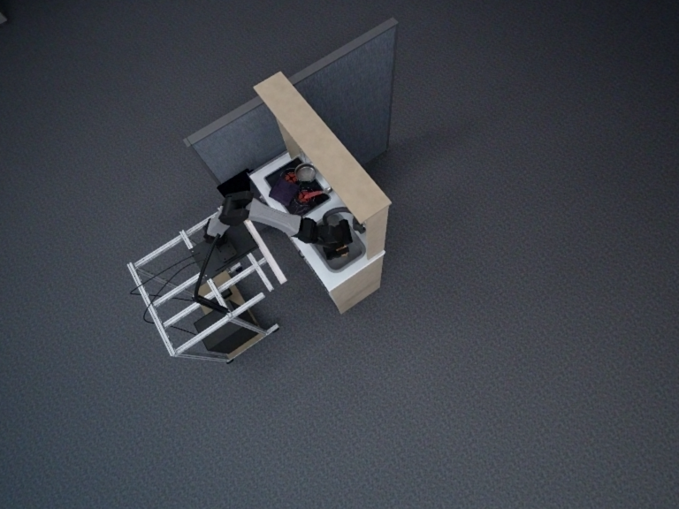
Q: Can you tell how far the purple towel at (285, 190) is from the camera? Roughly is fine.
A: I'd say 1.5 m.
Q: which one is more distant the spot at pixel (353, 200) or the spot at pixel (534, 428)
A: The spot at pixel (534, 428) is more distant.
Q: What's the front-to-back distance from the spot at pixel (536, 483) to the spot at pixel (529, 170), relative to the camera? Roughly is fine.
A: Around 0.5 m, I think.
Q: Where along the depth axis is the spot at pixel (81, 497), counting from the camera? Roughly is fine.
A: The depth is 1.8 m.
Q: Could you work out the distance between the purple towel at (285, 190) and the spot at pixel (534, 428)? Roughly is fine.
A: roughly 1.7 m
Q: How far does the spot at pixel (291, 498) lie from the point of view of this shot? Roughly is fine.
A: The depth is 1.7 m.
